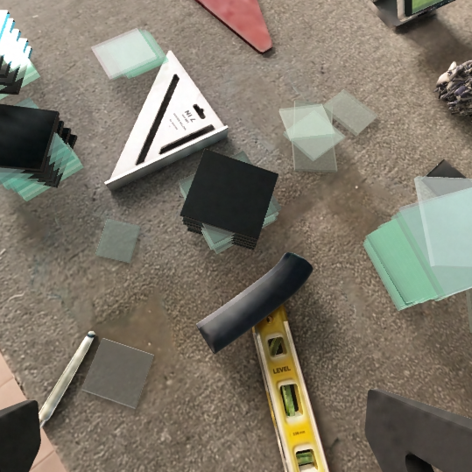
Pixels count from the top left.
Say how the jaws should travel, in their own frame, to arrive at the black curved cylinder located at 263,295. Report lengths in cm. right 6.7 centimeters, then down 3.6 centimeters, then forward 22.5 centimeters
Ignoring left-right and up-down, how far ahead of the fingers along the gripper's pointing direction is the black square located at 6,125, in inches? 12.0 inches
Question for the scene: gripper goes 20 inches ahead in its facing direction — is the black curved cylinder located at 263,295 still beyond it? no
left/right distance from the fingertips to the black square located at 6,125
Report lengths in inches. left 9.9 inches
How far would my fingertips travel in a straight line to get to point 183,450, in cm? 29.7 centimeters
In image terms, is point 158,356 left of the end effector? yes
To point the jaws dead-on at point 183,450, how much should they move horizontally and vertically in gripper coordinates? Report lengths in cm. left 2.1 centimeters, then down 21.1 centimeters
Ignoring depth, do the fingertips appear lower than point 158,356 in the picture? yes
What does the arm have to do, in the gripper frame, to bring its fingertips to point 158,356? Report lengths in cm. left 5.4 centimeters, then down 12.0 centimeters, then forward 24.8 centimeters
